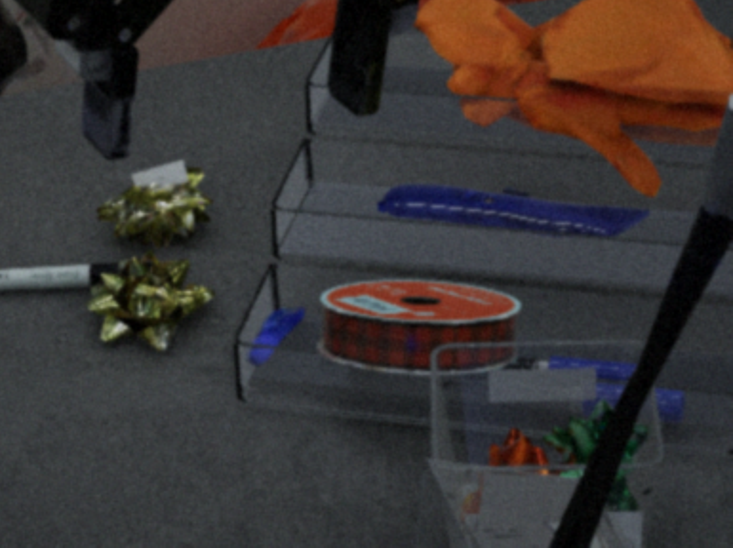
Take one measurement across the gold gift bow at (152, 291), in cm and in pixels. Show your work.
True size ≈ 6.0 cm
Edges: (107, 342), (179, 261)
Size in pixels = √((179 - 107)² + (342 - 261)²) = 108 px
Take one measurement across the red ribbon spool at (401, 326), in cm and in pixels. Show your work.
True size ≈ 9.4 cm
Edges: (322, 323), (515, 331)
Size in pixels = √((515 - 322)² + (331 - 323)²) = 193 px
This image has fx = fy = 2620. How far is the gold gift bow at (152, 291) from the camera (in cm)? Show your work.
Distance from the camera = focal length · true size / size in pixels = 2620 · 6.0 / 108 = 145.6 cm
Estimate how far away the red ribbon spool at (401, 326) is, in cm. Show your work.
Distance from the camera = focal length · true size / size in pixels = 2620 · 9.4 / 193 = 127.6 cm
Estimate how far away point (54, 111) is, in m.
1.615
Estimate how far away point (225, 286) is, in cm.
142.3
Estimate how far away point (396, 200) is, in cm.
138.1
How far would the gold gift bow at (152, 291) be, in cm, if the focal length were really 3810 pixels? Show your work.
Distance from the camera = focal length · true size / size in pixels = 3810 · 6.0 / 108 = 211.7 cm
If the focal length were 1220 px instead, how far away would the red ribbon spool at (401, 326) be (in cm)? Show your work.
Distance from the camera = focal length · true size / size in pixels = 1220 · 9.4 / 193 = 59.4 cm
